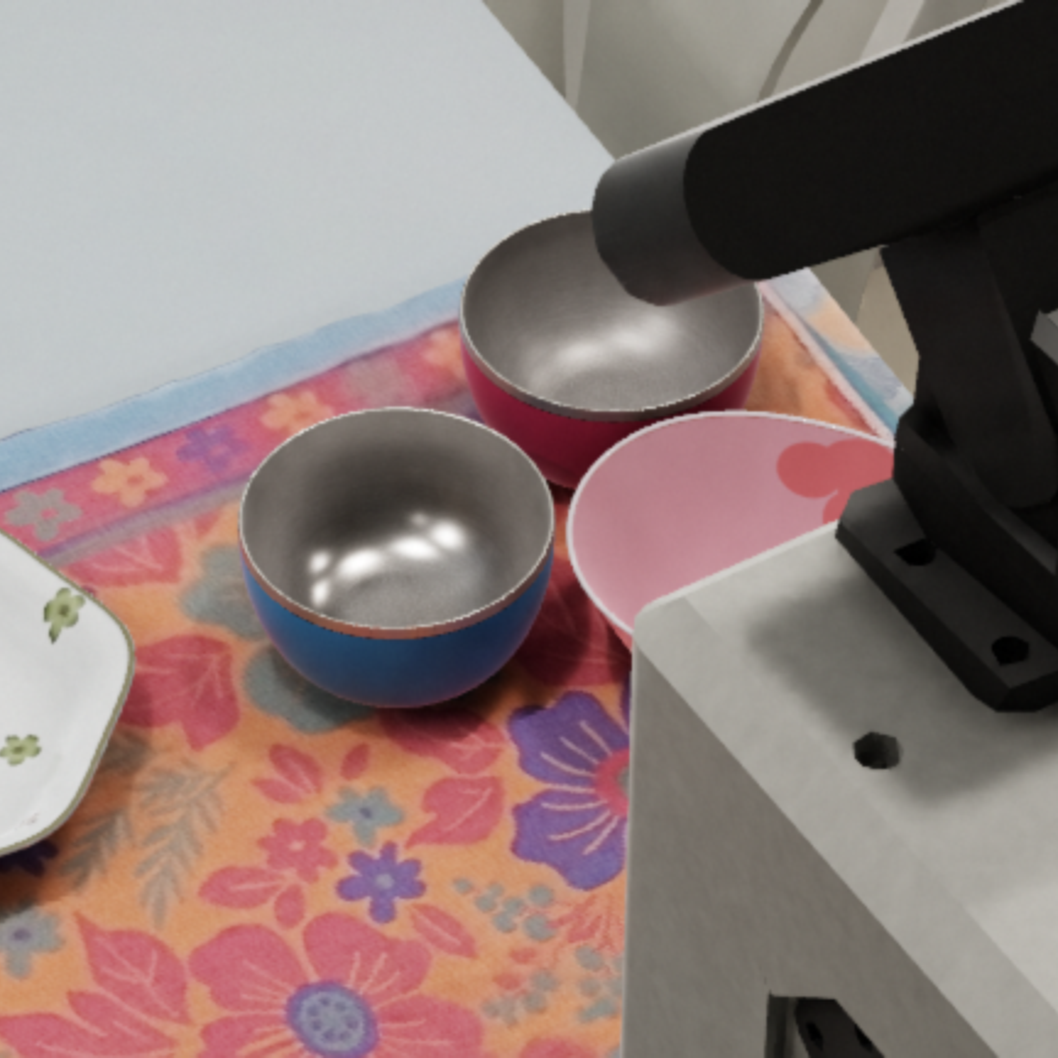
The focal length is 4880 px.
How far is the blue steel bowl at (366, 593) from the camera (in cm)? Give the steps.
Real size ≈ 12.0 cm
Edges: (240, 557), (552, 557)
Size in the image = 552 - 240 = 312 px
Distance = focal length × real size / size in the image = 4880 × 12.0 / 312 = 187.7 cm
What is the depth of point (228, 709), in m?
1.908
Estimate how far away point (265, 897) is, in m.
1.839
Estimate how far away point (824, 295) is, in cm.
210.0
